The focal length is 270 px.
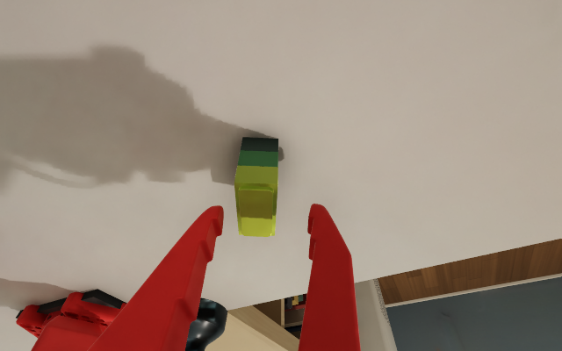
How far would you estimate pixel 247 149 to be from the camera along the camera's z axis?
0.112 metres

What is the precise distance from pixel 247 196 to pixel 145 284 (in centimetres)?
4.2

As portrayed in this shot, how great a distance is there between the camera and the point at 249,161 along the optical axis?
107 mm

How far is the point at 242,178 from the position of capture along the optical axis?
3.91 inches

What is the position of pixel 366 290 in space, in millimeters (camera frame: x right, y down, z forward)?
(375, 501, 1191)

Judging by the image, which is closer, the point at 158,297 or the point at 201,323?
the point at 158,297

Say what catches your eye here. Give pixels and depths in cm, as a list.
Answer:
- green toy brick [250,194]: 9.9 cm

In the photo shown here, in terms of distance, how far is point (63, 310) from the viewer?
0.210 meters

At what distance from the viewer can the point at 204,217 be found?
0.322ft

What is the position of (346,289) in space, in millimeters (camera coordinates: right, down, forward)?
(18, 32, 76)

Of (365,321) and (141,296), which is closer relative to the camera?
(141,296)

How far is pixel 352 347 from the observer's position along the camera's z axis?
0.211ft

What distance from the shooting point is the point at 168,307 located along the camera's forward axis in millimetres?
72

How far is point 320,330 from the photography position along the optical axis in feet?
0.221

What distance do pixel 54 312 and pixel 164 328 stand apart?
0.800ft

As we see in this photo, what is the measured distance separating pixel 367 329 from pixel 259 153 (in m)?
1.211

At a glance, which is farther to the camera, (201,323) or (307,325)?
(201,323)

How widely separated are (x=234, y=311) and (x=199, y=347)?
0.747ft
